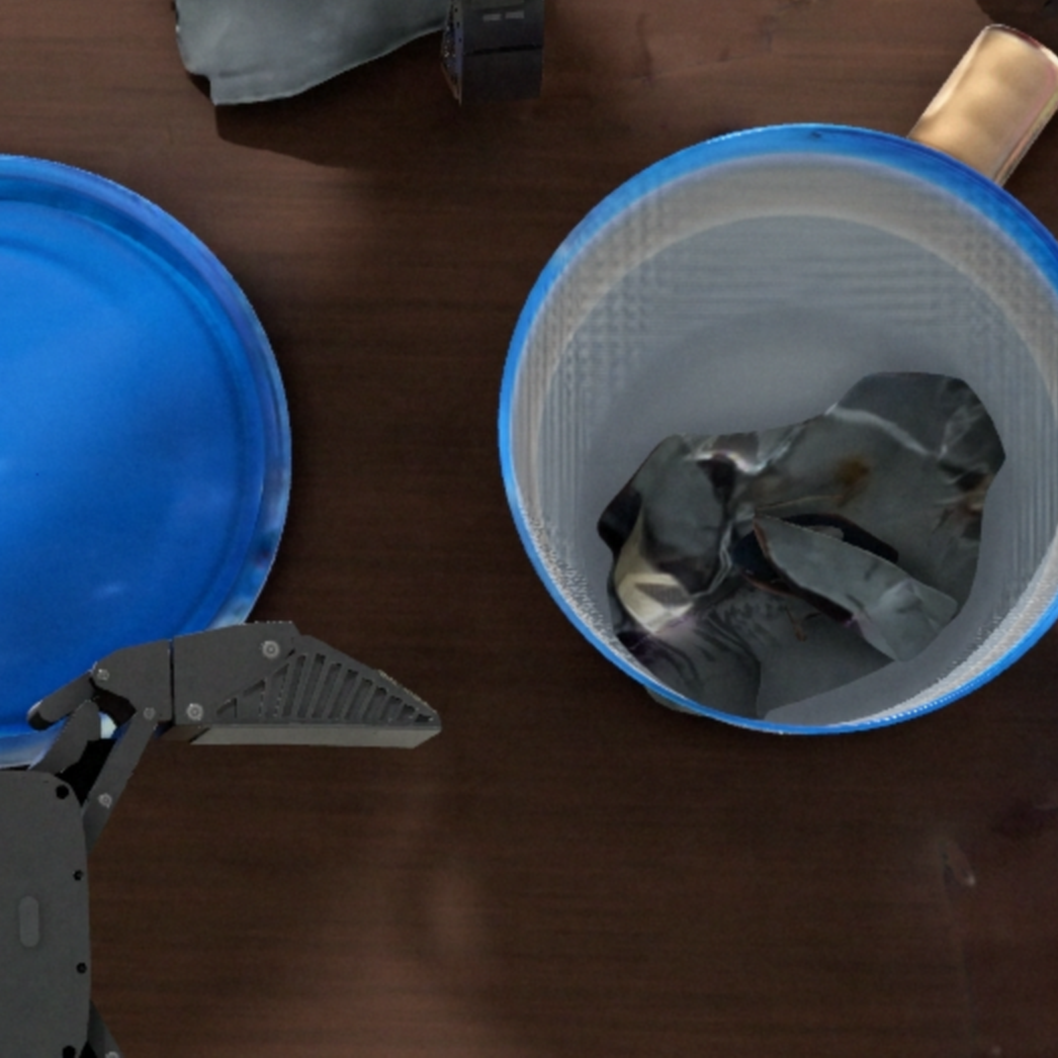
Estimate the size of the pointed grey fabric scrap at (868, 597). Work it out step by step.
Real size ≈ 6.3 cm
Opposite edges: (754, 531), (937, 637)
Size in the image = √((937 - 754)² + (637 - 531)²) = 211 px
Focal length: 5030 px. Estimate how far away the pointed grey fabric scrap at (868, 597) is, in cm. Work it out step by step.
Distance from the camera = focal length · real size / size in the image = 5030 · 6.3 / 211 = 150.2 cm
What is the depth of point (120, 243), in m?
1.564
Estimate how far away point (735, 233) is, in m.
1.495
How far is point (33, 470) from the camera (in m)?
1.546
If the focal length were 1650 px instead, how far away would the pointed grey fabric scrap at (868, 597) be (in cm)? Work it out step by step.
Distance from the camera = focal length · real size / size in the image = 1650 · 6.3 / 211 = 49.3 cm
